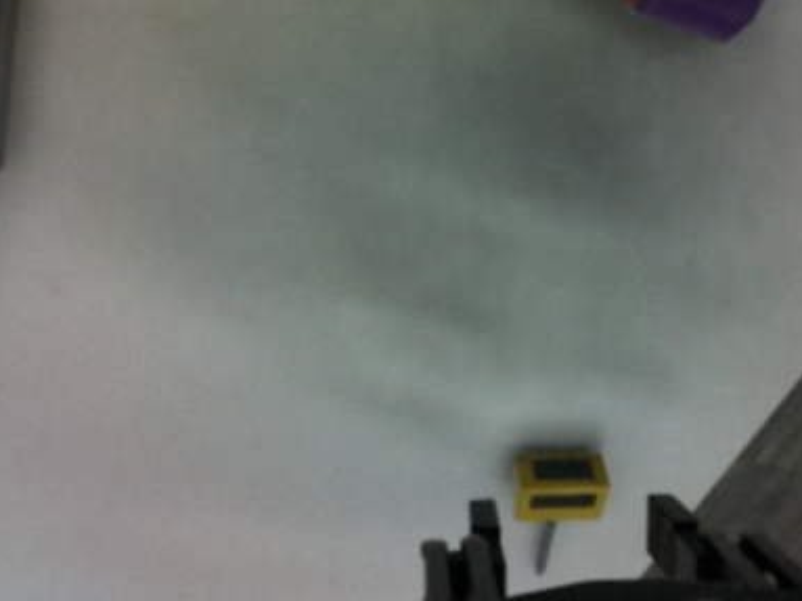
> Is the surface at (5, 570) right of the gripper or left of it?
1) right 2) left
2)
> Is the surface at (411, 340) right of the gripper or left of it?
1) left 2) right
1)
> Is the surface at (488, 365) right of the gripper or left of it?
1) left 2) right
1)
> I'm the arm. In my wrist camera, how far is the yellow measuring instrument above or below where I'm pointing?
Up: 0.2 in
> How much more forward travel do the fingers need to be level with the yellow measuring instrument?
0.8 in
> How far ahead of your fingertips is the surface at (411, 340), counting only the way the gripper faces?
0.4 in
